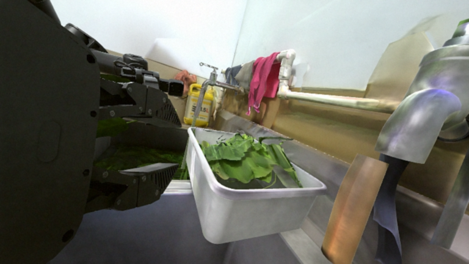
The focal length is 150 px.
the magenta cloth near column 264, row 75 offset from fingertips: Right by 17.0 cm / up by 22.9 cm / forward by 28.1 cm.
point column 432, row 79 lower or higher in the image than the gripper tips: Higher.
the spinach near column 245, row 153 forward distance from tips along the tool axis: 11.5 cm.
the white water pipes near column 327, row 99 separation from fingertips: 30.8 cm.
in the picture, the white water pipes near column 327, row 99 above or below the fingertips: Above.
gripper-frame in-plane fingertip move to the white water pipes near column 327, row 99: Right by 26.9 cm / up by 9.4 cm.
